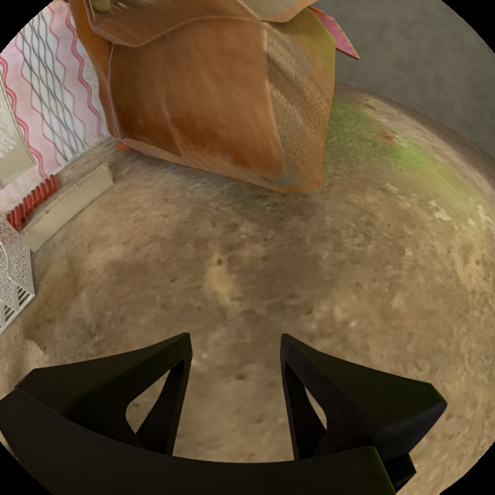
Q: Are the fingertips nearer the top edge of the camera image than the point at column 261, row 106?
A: No.
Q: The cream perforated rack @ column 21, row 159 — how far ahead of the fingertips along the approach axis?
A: Approx. 129 millimetres.
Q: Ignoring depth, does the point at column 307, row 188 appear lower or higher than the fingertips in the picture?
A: Higher.
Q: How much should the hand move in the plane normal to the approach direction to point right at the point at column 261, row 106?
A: Right 30 millimetres / up 253 millimetres.
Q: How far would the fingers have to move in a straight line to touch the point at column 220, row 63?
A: Approx. 415 millimetres.
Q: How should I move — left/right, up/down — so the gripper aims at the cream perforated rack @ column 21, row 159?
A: Left 364 millimetres / up 170 millimetres.
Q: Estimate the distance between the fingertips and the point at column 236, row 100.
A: Approx. 401 millimetres.
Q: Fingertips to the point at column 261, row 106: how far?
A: Approx. 386 millimetres.
